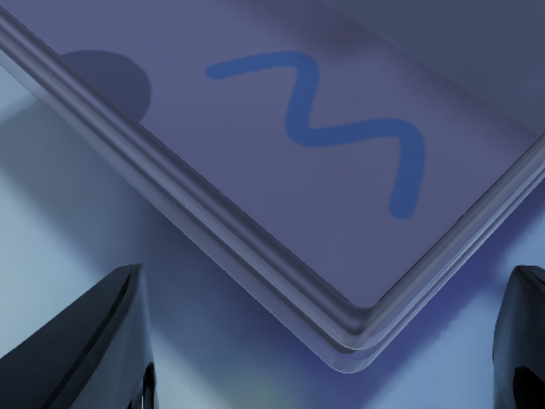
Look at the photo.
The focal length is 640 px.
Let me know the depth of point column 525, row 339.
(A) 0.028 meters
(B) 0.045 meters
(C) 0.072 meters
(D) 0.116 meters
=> C
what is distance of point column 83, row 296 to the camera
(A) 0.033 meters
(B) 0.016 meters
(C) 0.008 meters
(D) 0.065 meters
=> D
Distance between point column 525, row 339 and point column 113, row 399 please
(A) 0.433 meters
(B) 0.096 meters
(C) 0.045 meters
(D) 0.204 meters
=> C
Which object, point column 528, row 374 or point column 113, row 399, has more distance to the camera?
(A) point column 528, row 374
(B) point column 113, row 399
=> A
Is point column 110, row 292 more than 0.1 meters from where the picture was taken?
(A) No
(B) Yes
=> A
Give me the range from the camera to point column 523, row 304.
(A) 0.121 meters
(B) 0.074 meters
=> B
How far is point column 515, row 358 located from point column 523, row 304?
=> 0.006 meters
